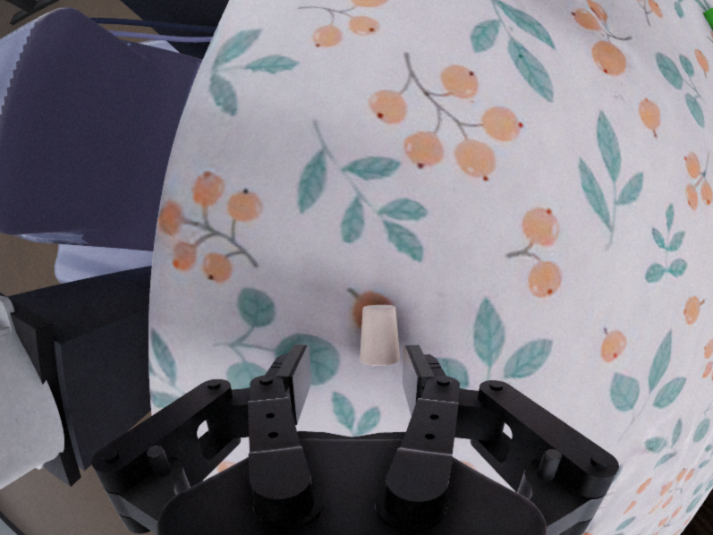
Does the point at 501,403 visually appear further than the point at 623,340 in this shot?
No

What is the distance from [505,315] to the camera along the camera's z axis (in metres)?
0.167

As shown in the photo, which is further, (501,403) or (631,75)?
(631,75)

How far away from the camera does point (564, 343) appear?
6.56 inches

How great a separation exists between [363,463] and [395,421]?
11.7 cm

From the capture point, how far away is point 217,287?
0.558ft

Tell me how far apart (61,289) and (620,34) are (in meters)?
0.595

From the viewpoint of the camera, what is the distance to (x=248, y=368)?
0.571ft

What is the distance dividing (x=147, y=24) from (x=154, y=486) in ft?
1.453

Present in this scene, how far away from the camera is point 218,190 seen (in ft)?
0.539

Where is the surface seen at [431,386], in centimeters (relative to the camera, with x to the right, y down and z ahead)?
(2.6, 4.0, 10.4)

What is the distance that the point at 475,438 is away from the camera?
99 millimetres

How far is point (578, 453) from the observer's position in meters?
0.060

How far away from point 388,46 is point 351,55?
21mm

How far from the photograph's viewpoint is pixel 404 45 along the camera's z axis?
15.2cm

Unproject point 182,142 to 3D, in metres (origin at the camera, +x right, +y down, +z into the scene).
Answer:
(-0.101, -0.073, 0.162)
